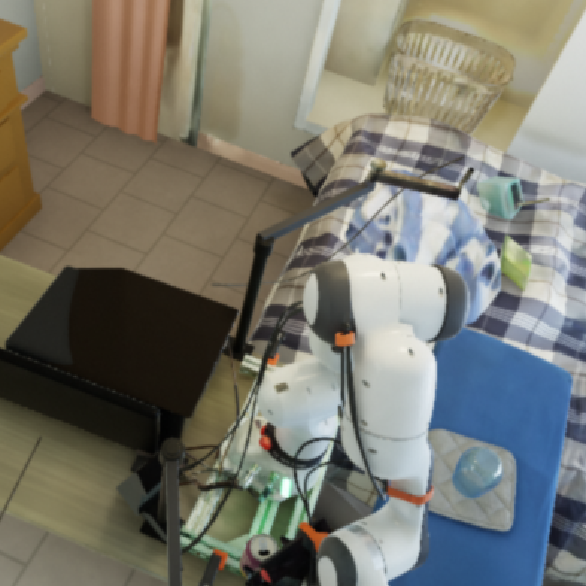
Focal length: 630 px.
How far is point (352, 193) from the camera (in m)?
1.405
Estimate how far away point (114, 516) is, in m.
1.331
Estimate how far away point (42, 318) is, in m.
1.414
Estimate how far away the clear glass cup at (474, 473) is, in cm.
136.5
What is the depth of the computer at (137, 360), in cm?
143.8
